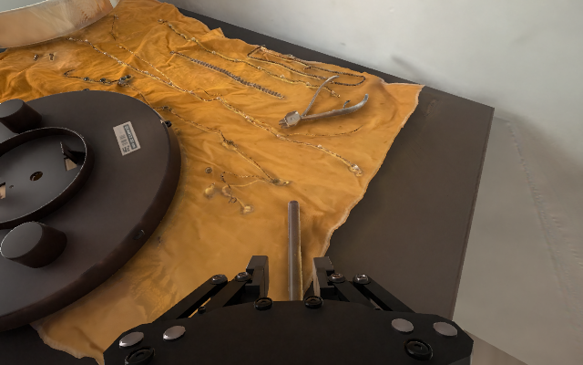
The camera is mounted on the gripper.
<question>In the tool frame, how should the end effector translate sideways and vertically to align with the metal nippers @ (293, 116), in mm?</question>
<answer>3 mm right, 100 mm up</answer>
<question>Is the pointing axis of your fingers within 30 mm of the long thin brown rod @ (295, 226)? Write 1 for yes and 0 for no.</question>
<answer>1</answer>
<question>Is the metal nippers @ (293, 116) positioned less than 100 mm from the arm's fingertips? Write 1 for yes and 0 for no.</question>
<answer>0</answer>
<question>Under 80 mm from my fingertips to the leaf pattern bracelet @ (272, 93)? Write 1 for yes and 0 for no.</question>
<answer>0</answer>
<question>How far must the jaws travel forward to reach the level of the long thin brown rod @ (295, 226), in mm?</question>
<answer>around 43 mm</answer>
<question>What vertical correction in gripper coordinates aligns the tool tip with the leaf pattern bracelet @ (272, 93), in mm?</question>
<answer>130 mm up</answer>
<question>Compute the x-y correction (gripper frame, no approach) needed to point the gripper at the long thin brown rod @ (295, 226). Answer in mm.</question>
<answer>3 mm right, 13 mm up</answer>
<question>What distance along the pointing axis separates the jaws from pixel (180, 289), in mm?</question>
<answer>around 27 mm</answer>
